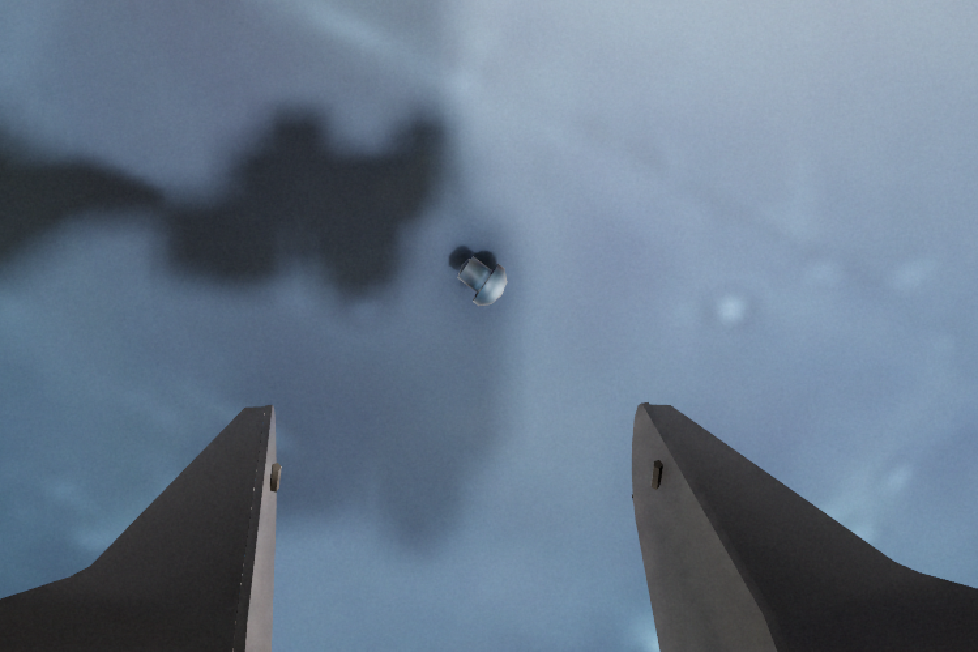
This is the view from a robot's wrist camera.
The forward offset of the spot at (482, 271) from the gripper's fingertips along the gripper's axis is 5.2 cm.
